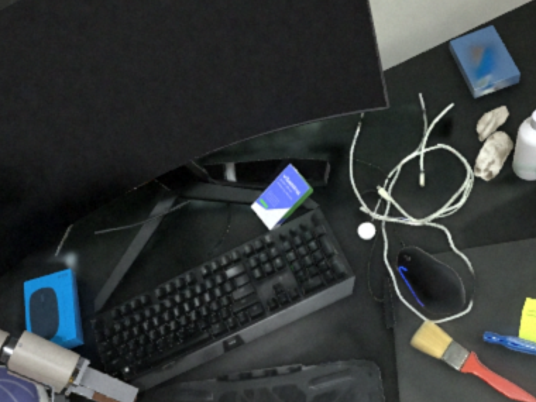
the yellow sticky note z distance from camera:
83.9 cm
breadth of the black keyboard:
14.6 cm
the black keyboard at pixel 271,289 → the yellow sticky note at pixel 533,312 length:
38.6 cm
